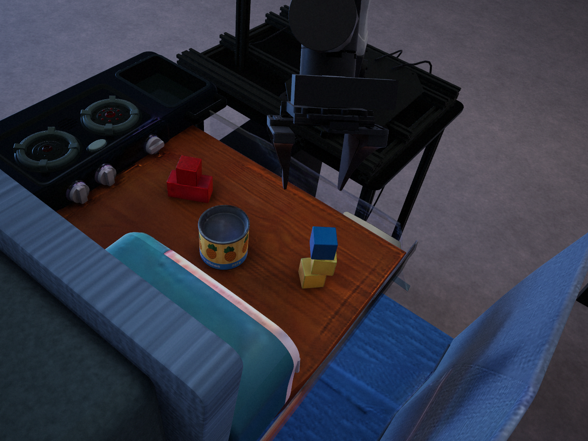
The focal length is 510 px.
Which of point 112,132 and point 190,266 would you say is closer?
point 190,266

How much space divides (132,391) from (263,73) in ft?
2.928

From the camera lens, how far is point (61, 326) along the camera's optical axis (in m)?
0.268

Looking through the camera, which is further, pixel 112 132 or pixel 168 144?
pixel 168 144

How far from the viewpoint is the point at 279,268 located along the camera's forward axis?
2.239 feet

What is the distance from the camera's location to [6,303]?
0.272 m

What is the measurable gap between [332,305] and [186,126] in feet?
1.334

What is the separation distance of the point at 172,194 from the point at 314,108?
1.057 feet

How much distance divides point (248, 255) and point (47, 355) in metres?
0.441

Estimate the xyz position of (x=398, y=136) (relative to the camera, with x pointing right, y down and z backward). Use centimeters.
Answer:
(18.9, -15.1, -91.4)

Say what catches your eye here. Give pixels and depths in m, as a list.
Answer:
- yellow block (328, 269): 0.636 m
- red rectangular block (204, 188): 0.727 m
- stove knob (77, 191): 0.700 m
- blue cube (325, 251): 0.612 m

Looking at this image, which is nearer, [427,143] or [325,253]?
[325,253]

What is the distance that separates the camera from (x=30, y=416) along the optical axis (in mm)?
235

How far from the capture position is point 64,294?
0.930 ft

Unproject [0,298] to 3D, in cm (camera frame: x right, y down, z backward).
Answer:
(-15.8, 4.2, -27.4)

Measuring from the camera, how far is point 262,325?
0.450 m

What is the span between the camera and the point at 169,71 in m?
0.925

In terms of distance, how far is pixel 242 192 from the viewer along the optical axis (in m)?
0.771
